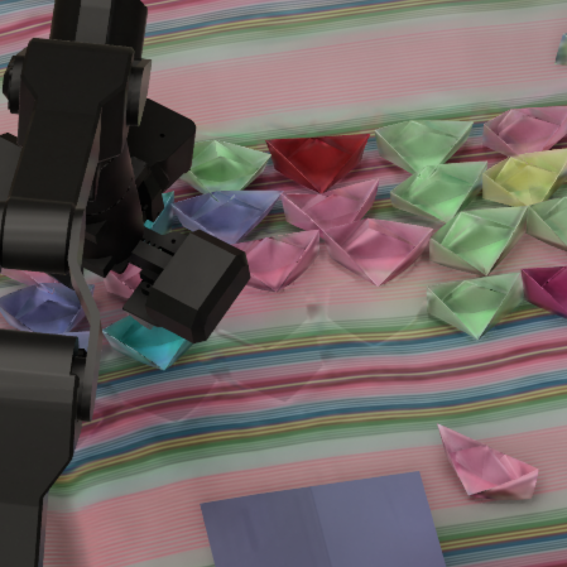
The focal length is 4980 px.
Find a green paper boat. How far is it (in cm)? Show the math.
Pixel: (404, 153)
Endpoints: (377, 149), (458, 149)
Size in pixels = 458 - 377 = 81 px
Real size ~ 5.3 cm
Distance = focal length * real size / size in pixels = 4980 * 5.3 / 81 = 325.9 cm
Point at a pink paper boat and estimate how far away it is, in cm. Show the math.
Pixel: (346, 207)
Endpoints: (285, 218), (372, 205)
Size in pixels = sqrt((372 - 285)**2 + (218 - 205)**2) = 88 px
Real size ~ 5.8 cm
Distance = focal length * real size / size in pixels = 4980 * 5.8 / 88 = 328.2 cm
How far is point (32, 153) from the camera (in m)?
2.80
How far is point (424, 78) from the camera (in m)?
3.33
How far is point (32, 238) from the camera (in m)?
2.73
